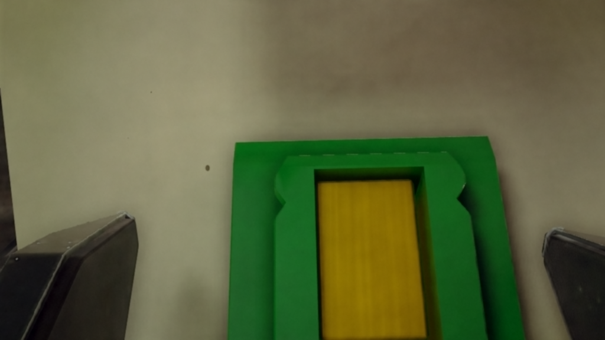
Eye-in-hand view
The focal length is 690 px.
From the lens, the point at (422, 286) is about 10.2 centimeters away.
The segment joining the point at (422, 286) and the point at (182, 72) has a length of 6.9 centimeters.
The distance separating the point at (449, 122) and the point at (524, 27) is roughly 3.0 centimeters.
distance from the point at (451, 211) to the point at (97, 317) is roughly 5.3 centimeters
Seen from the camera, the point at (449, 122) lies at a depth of 13.5 centimeters.
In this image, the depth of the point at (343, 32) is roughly 14.6 centimeters.
